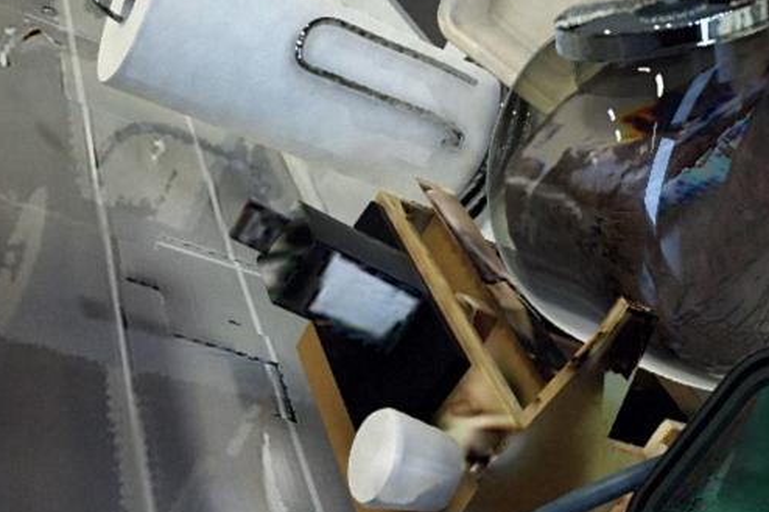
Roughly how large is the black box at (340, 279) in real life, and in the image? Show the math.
Physical size ≈ 10.8 cm
Endpoints: (233, 226), (416, 317)
Size in the image = √((416 − 233)² + (317 − 226)²) = 204 px
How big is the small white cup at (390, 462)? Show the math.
Physical size ≈ 5.7 cm
Endpoints: (351, 449), (457, 484)
Size in the image = √((457 − 351)² + (484 − 449)²) = 112 px
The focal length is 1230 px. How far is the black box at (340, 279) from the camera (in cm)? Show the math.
Depth = focal length × physical size ÷ size in the image = 1230 × 10.8 ÷ 204 = 65.1 cm
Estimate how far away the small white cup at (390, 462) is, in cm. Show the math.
Depth = focal length × physical size ÷ size in the image = 1230 × 5.7 ÷ 112 = 62.6 cm
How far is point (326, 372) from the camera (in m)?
0.77
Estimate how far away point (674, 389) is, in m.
0.75
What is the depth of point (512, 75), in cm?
92.2
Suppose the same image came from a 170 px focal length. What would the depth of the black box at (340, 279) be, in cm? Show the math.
Depth = focal length × physical size ÷ size in the image = 170 × 10.8 ÷ 204 = 9.0 cm
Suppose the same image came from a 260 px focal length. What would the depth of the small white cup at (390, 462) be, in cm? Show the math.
Depth = focal length × physical size ÷ size in the image = 260 × 5.7 ÷ 112 = 13.2 cm
